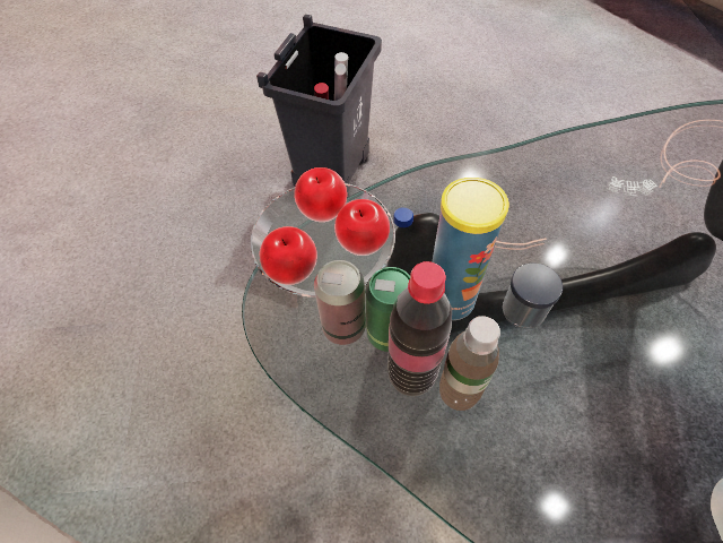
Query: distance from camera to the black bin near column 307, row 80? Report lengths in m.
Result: 1.21 m
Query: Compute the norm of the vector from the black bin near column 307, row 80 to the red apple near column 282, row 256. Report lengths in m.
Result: 0.73 m
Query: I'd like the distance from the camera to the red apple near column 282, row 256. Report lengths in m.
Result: 0.63 m
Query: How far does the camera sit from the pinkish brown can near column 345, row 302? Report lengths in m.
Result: 0.55 m
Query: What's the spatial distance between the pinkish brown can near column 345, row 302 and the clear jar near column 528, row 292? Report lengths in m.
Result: 0.22 m
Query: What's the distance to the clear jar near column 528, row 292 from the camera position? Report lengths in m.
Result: 0.60 m
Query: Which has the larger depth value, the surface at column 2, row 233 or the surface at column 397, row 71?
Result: The surface at column 397, row 71
